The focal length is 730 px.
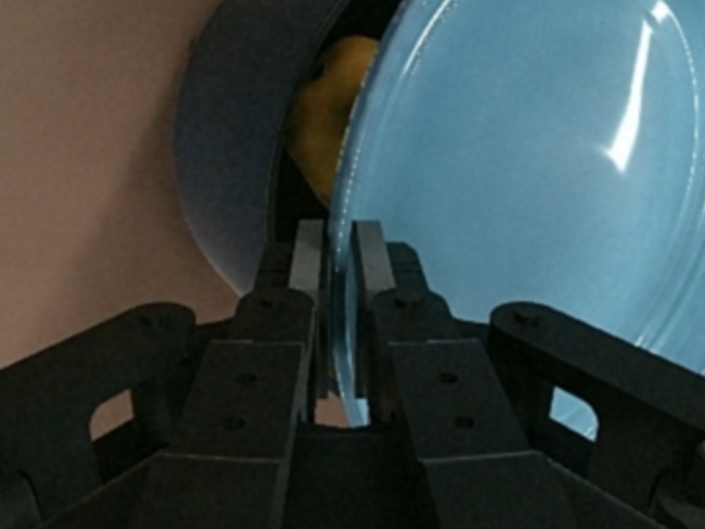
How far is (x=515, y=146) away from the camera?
18.6 centimetres

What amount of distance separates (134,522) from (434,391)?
38 mm

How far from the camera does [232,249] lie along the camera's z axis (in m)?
0.21

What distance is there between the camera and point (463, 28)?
16.5 cm

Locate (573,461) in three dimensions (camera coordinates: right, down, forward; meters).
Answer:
(0.034, 0.031, 0.108)

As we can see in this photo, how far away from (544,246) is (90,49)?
158 millimetres

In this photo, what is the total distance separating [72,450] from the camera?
0.301ft

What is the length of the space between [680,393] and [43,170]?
21.0cm

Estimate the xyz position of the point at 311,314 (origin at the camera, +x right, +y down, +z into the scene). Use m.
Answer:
(-0.006, 0.008, 0.111)

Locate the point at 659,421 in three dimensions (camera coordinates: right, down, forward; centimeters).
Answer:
(3.9, 2.0, 8.7)

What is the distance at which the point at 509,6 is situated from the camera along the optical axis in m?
0.17

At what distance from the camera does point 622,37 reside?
0.646 feet

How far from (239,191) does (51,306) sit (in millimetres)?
101

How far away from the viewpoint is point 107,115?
0.24 m

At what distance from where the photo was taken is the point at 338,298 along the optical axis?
0.14 meters

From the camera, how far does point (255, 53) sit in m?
0.19
